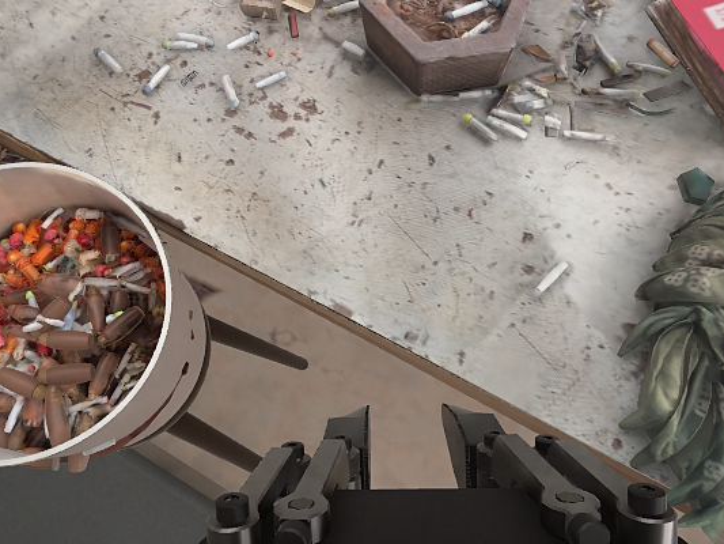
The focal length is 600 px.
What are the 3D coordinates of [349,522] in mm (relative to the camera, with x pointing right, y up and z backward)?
(-3, -51, -122)

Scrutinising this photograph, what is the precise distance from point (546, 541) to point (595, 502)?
12 mm

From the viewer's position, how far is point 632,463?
1.064 feet

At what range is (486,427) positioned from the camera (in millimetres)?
180

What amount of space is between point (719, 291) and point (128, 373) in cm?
37.4

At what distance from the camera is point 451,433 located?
19.8 cm

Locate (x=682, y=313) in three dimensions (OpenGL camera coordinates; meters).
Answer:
(0.171, -0.022, -0.325)

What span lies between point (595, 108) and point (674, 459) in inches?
8.87

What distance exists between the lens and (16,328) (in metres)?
0.408

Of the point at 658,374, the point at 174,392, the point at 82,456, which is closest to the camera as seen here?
the point at 658,374

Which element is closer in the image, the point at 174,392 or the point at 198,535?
the point at 174,392

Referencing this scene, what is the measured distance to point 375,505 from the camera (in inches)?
5.08

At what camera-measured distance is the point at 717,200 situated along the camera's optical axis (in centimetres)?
36.7

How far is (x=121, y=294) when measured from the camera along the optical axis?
0.418 metres

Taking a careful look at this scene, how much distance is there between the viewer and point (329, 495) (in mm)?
130

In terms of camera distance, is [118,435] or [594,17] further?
[594,17]
